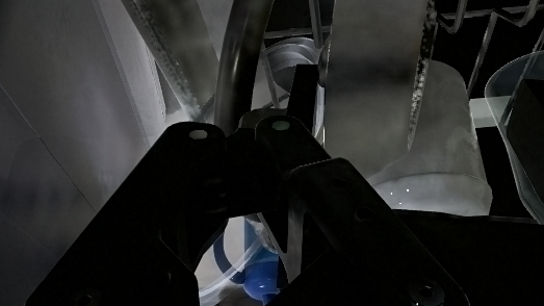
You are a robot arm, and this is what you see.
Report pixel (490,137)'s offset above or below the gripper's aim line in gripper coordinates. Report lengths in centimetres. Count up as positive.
-11.6
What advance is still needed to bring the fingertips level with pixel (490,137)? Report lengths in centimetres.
16.4
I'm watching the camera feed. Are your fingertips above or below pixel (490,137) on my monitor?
Above.
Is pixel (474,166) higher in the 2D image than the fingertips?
No.
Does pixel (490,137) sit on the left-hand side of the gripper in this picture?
No.
